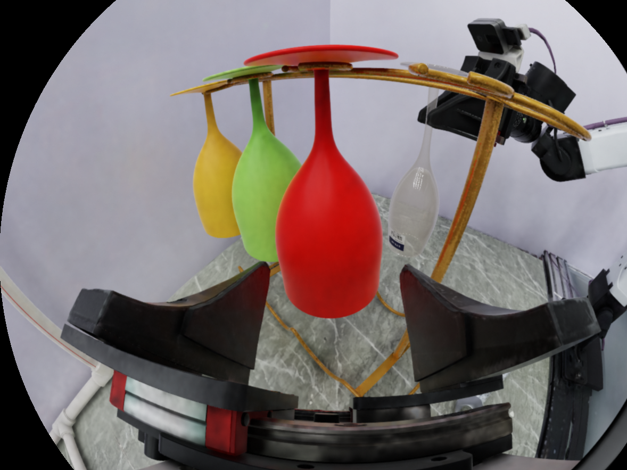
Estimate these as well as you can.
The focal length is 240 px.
**Question:** Which side would I find the clear wine glass at x=410, y=239 on relative to my fingers, left or right?
**Answer:** From what I can see, right.

**Question:** Along the gripper's pointing direction, how far is the fingertip plane from point x=210, y=246 (centimetres)?
**Answer:** Something like 19.3 cm.

**Question:** What's the distance from the claw tips to the red wine glass at x=328, y=215 (centimetres)?
**Answer:** approx 3.1 cm

**Question:** Could you work out how far sideways the hand needs to shift to line up with the yellow wine glass at x=223, y=224 (centimetres)?
**Answer:** Something like 12.5 cm left.

